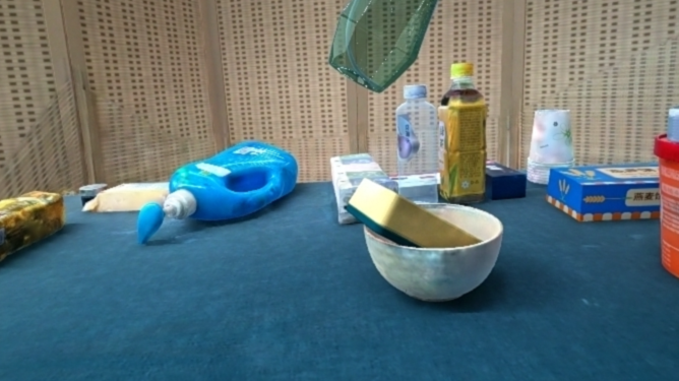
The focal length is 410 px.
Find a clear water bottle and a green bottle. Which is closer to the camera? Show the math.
Clear water bottle: at (415, 143), depth: about 55.1 cm
Green bottle: at (395, 6), depth: about 41.0 cm
Compare the depths: 41.0 < 55.1
Answer: green bottle
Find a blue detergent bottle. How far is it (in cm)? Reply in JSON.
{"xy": [239, 188], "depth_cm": 60.8}
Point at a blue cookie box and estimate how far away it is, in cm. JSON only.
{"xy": [630, 200], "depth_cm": 49.0}
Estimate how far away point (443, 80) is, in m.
1.269
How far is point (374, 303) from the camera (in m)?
0.336
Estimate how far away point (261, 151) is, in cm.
69.0
